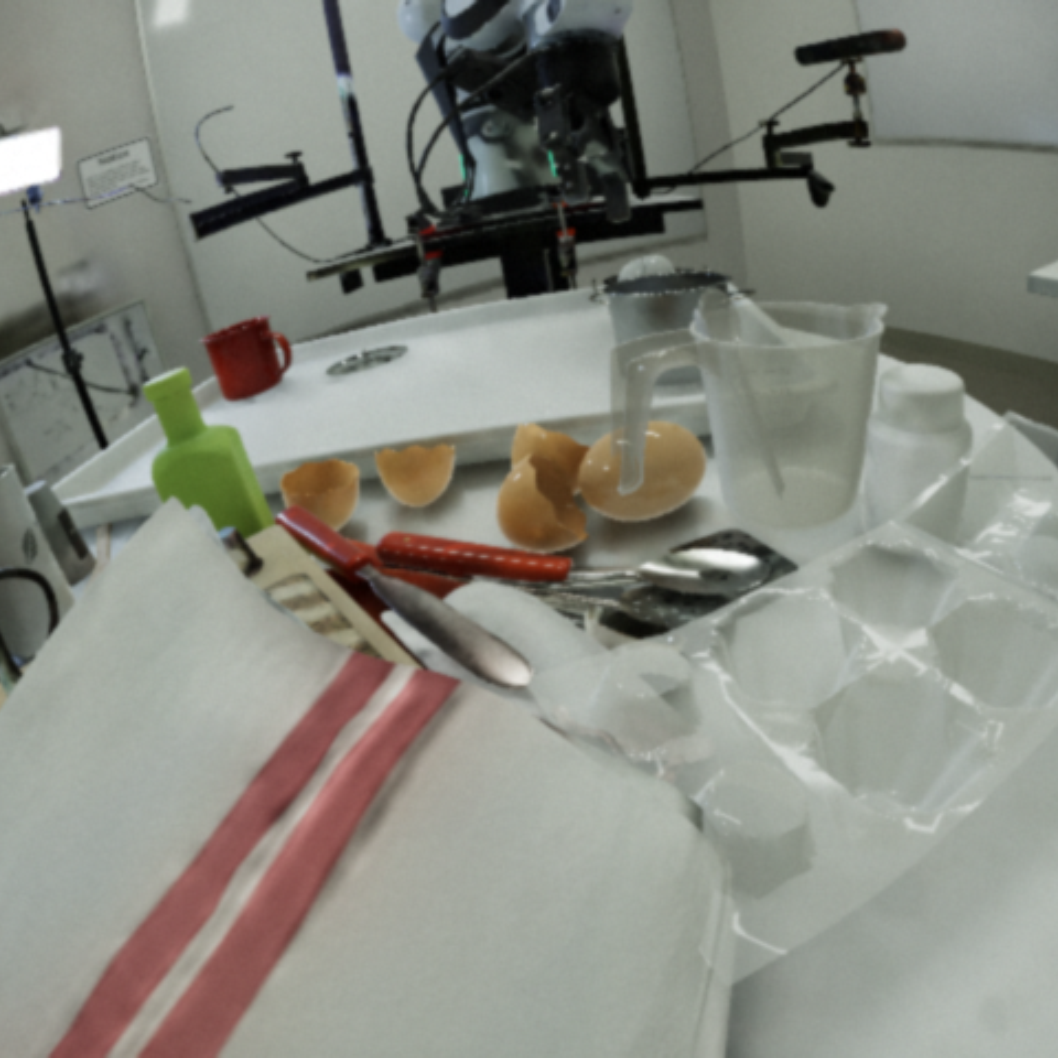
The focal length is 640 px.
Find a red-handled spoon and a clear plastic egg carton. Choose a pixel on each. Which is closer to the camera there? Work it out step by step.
Red-handled spoon: pixel (673, 571), depth ≈ 25.1 cm
Clear plastic egg carton: pixel (995, 655), depth ≈ 15.7 cm
Compare the depths: 15.7 < 25.1
Closer: clear plastic egg carton
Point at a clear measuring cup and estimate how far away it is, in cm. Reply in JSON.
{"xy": [768, 402], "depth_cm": 23.4}
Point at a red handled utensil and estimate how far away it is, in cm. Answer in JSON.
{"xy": [466, 651], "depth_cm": 19.5}
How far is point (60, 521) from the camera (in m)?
0.341
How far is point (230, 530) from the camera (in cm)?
20.9
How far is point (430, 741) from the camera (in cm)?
10.2
